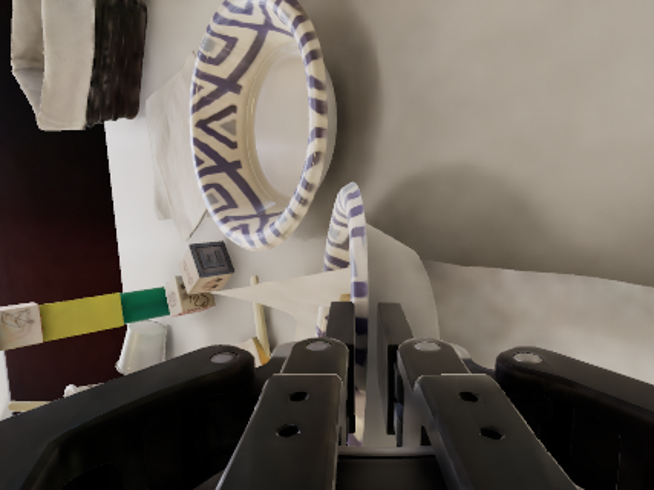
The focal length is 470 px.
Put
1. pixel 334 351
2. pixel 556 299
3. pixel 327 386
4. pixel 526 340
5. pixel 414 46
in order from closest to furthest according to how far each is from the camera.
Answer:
1. pixel 327 386
2. pixel 334 351
3. pixel 556 299
4. pixel 526 340
5. pixel 414 46

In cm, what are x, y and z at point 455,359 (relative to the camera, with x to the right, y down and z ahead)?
(2.4, 2.2, 8.7)

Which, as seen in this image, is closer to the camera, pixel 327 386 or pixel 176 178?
pixel 327 386

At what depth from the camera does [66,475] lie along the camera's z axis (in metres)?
0.065

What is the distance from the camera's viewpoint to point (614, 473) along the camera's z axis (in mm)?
78

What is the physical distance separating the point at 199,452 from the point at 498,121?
0.165 meters

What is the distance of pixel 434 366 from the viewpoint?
0.084m

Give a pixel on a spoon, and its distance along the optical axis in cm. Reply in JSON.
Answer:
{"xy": [262, 336], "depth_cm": 33.9}

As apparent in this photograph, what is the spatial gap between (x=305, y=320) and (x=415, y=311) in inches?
6.17

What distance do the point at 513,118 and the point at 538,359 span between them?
12.6 centimetres

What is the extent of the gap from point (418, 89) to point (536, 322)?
12.0cm

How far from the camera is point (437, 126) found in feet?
0.699

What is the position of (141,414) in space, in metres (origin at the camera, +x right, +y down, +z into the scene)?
(-0.029, 0.026, 0.074)

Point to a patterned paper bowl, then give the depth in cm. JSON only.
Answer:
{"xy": [264, 52], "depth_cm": 30.3}

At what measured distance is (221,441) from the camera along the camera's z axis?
89 millimetres

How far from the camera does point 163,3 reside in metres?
0.433

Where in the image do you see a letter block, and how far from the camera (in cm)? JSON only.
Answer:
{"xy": [196, 270], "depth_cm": 36.0}

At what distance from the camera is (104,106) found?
478 millimetres

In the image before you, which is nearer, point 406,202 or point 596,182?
point 596,182

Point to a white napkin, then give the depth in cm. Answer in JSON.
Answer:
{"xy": [163, 210], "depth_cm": 47.4}

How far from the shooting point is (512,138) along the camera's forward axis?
185mm
